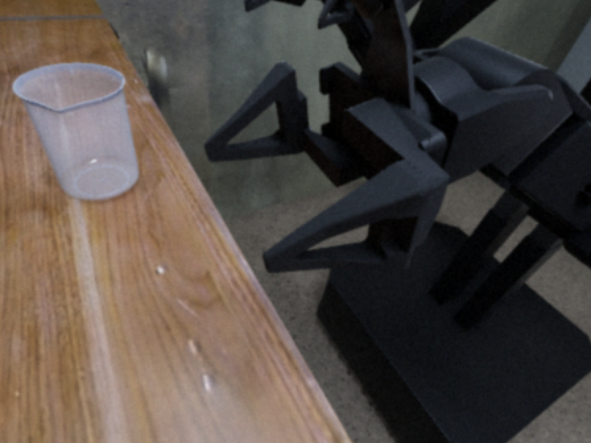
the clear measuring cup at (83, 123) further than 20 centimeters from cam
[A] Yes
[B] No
A
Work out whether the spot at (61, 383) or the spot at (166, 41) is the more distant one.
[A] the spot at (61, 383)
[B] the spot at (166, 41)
B
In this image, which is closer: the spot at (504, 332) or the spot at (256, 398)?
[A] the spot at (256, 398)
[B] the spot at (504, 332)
A
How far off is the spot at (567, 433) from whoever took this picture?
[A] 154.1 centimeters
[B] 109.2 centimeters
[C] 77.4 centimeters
B
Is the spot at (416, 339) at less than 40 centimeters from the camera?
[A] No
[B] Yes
A
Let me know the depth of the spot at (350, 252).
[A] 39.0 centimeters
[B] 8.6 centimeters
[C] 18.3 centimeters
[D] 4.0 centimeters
C
